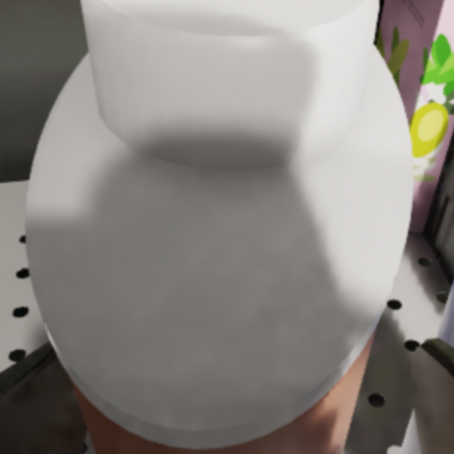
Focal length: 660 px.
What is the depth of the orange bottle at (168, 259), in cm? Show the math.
True span ≈ 4.2 cm
Endpoints: (26, 259), (400, 259)
Apparent span = 400 - 26 = 374 px
Depth = focal length * true span / apparent span = 660 * 4.2 / 374 = 7.4 cm
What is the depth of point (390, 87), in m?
0.10
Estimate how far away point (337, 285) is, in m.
0.07
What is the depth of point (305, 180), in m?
0.08
